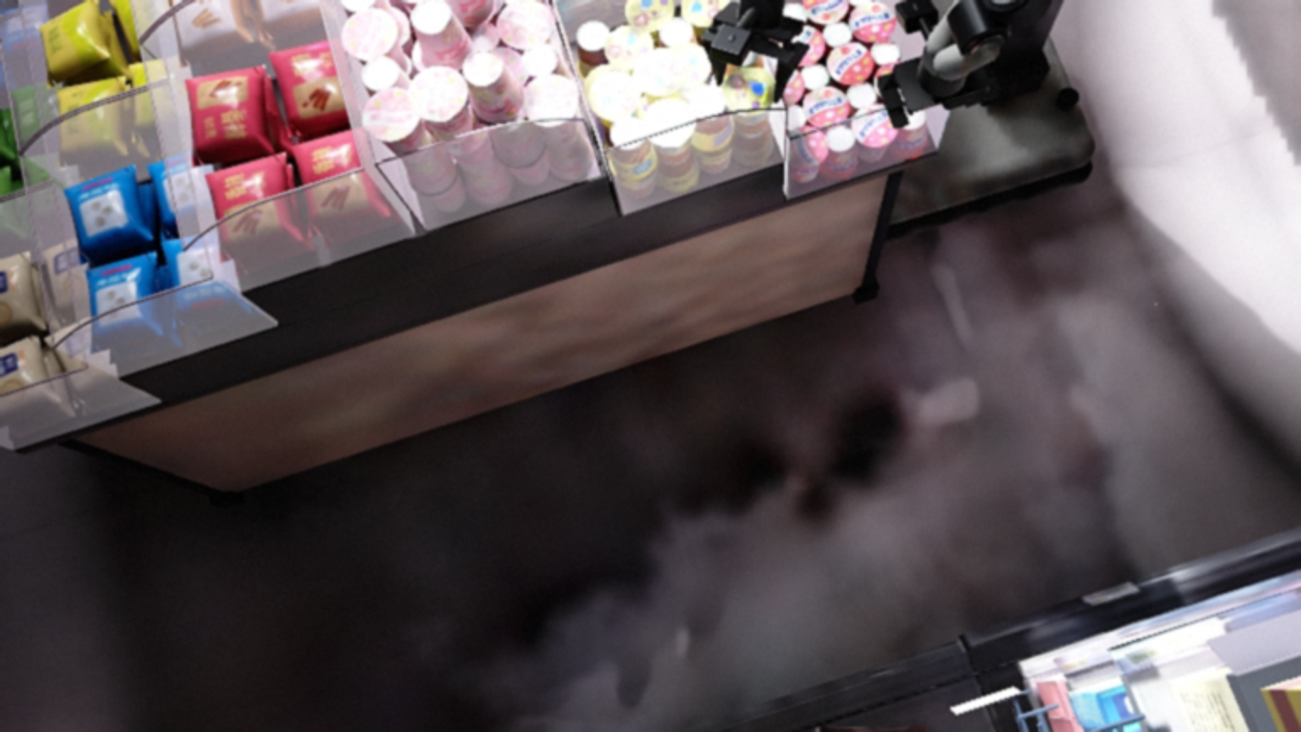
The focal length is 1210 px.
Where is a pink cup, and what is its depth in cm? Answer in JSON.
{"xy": [439, 95], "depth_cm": 136.6}
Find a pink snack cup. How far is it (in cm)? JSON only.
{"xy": [847, 60], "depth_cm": 183.3}
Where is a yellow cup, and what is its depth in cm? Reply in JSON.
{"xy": [617, 92], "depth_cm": 160.1}
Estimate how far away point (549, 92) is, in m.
1.446
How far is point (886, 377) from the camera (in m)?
2.473
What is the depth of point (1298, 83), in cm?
255.1
